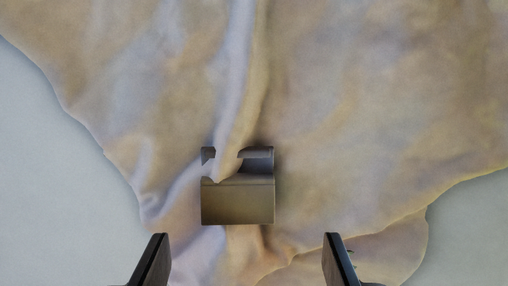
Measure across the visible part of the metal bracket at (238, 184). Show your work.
Real size ≈ 4.2 cm
Edges: (200, 186), (274, 184)
Size in the image = √((274 − 200)² + (186 − 184)²) = 74 px
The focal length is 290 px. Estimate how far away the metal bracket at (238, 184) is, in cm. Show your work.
Depth = focal length × real size / size in the image = 290 × 4.2 / 74 = 16.5 cm
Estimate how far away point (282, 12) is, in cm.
15.0
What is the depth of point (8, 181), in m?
0.192
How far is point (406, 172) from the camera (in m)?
0.176
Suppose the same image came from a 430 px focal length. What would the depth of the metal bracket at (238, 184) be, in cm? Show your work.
Depth = focal length × real size / size in the image = 430 × 4.2 / 74 = 24.4 cm
